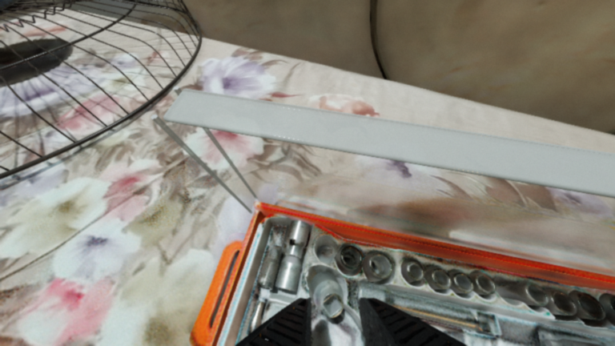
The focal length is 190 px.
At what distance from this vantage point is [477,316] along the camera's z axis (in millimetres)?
99

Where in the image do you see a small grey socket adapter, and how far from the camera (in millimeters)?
(271, 261), 113 millimeters

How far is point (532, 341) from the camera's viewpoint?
0.334 feet

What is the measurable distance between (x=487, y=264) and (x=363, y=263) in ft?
0.255

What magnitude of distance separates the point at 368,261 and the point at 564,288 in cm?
10.7

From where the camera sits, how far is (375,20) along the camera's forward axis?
0.782 ft

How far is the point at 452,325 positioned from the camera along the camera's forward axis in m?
0.105

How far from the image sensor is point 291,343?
0.049 m

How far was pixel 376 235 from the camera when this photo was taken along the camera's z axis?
115 mm

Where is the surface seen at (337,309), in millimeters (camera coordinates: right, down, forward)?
(16, 71, 97)

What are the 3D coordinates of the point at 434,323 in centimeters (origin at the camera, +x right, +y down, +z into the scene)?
(7.1, 8.4, 10.5)

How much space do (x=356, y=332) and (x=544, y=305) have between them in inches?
3.88

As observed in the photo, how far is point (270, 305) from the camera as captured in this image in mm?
106

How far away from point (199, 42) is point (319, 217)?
0.345 meters

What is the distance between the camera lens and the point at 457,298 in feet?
0.334

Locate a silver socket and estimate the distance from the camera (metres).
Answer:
(327, 288), 0.102 metres
